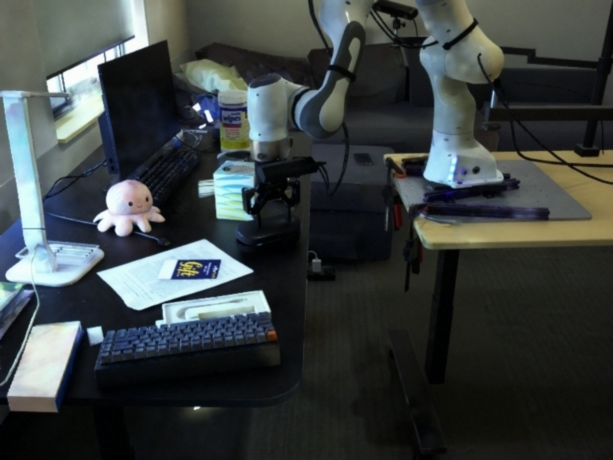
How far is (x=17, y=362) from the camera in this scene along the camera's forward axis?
109.0cm

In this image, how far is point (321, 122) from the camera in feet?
4.25

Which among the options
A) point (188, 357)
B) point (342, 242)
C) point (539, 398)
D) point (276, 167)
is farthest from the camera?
point (342, 242)

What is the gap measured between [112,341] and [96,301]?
0.22m

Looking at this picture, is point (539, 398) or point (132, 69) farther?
point (539, 398)

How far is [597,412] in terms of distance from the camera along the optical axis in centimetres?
201.2

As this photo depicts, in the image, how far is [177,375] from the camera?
41.21 inches

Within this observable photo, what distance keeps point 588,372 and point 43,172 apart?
6.704 ft

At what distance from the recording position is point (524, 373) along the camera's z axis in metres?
2.20

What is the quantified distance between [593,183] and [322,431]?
44.44 inches

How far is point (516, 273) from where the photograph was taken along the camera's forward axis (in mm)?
2866

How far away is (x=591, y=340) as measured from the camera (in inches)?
93.61

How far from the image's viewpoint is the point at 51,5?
7.313 ft

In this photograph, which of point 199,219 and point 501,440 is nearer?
point 199,219

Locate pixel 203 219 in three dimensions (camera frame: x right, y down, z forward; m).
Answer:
(-0.282, -0.029, 1.661)

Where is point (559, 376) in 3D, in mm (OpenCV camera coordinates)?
(907, 524, 2181)

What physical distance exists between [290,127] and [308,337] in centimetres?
121.3

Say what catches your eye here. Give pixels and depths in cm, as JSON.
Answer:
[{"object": "dark keyboard", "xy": [137, 347], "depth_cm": 105.0}, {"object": "desk lamp", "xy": [30, 200], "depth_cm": 130.0}, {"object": "black computer monitor", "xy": [147, 126], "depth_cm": 184.0}, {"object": "white paper sheets", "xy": [128, 281], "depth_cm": 134.8}, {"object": "gift card", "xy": [171, 269], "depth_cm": 139.3}]
